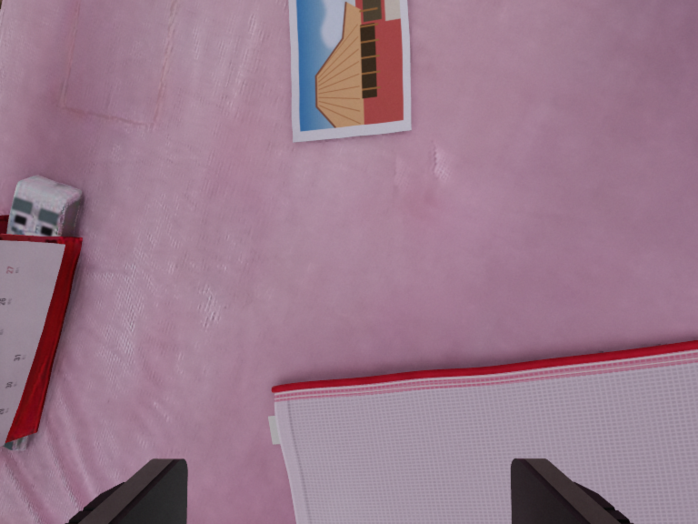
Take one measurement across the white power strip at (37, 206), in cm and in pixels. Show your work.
Physical size ≈ 5.9 cm
Opposite edges: (12, 201), (77, 216)
Size in the image = √((77 − 12)² + (216 − 201)²) = 67 px
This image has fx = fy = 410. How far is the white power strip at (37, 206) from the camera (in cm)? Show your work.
Depth = focal length × physical size / size in the image = 410 × 5.9 / 67 = 36.1 cm
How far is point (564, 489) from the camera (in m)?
0.078
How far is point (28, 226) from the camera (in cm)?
37.3
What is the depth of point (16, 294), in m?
0.332
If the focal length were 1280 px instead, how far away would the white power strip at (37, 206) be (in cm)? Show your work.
Depth = focal length × physical size / size in the image = 1280 × 5.9 / 67 = 112.7 cm
